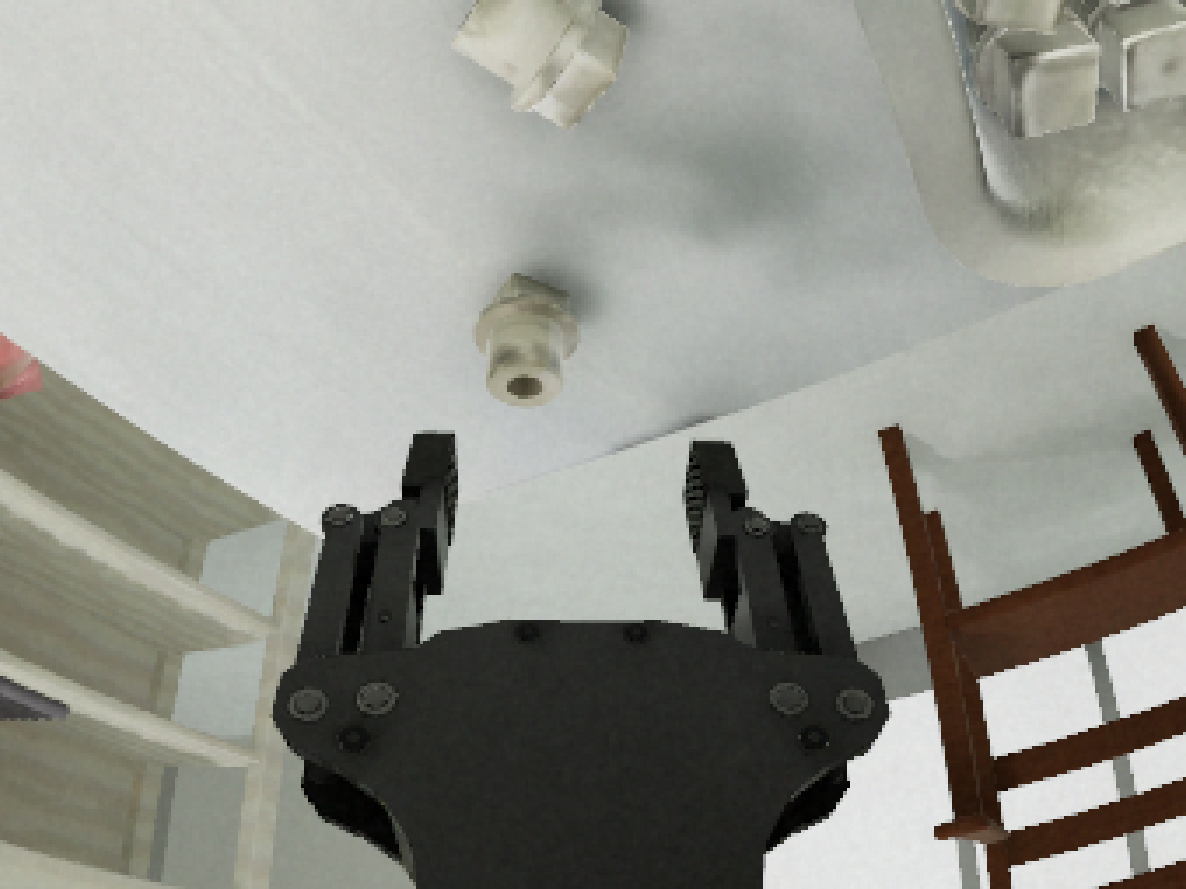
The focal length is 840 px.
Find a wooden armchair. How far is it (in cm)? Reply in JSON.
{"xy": [1149, 593], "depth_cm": 110.2}
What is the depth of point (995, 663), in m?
1.298
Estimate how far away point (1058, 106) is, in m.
0.138
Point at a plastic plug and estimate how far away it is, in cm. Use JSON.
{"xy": [519, 355], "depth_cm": 20.1}
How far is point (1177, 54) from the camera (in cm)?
12.5
